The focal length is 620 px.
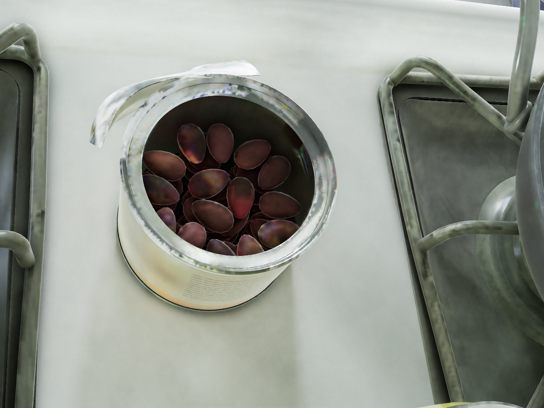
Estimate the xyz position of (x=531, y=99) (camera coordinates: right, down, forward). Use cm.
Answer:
(16.2, -6.5, 38.5)

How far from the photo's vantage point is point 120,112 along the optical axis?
0.840 ft

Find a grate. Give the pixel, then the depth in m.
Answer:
(24,383), 0.241 m

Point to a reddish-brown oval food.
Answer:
(220, 223)

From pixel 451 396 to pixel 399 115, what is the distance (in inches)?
6.13

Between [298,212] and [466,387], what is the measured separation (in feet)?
0.43

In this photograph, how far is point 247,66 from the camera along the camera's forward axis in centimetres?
26.0

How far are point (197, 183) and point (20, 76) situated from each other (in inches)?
4.37

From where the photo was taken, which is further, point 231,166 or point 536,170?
point 231,166

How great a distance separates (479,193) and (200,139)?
0.600 feet

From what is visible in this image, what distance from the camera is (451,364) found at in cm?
29.3

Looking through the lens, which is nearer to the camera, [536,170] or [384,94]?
[536,170]

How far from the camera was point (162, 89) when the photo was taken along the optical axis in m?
0.24

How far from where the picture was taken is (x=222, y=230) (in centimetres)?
25.7

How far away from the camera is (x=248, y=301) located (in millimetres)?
284

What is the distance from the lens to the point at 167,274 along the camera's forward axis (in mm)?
243

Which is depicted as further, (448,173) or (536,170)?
(448,173)

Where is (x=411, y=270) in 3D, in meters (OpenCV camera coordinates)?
(0.072, 0.034, 0.316)

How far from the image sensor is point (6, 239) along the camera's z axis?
0.753ft
